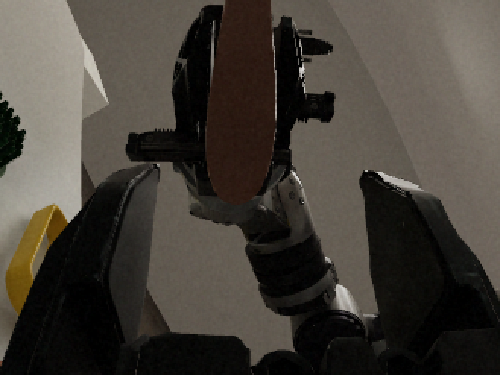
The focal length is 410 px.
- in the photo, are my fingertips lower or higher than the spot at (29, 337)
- higher
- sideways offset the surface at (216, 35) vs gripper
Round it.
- left by 2 centimeters
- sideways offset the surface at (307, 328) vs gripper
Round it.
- right by 6 centimeters
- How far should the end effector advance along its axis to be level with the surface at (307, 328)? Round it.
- 11 centimeters
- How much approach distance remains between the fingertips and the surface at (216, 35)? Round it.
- 14 centimeters
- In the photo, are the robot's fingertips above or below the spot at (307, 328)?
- above
